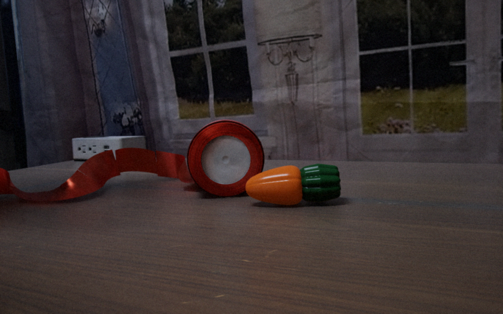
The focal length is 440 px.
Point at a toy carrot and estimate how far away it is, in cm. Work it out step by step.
Pixel: (270, 183)
Edges: (245, 188), (340, 181)
Apparent span = sqrt((340 - 245)^2 + (188 - 181)^2) = 95 px
True span: about 9.2 cm
Distance = focal length * true span / apparent span = 440 * 9.2 / 95 = 42.6 cm
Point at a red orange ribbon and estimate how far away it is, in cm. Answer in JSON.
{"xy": [214, 160], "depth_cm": 48.1}
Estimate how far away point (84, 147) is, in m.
0.900
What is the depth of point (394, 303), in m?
0.219
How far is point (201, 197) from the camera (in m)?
0.495
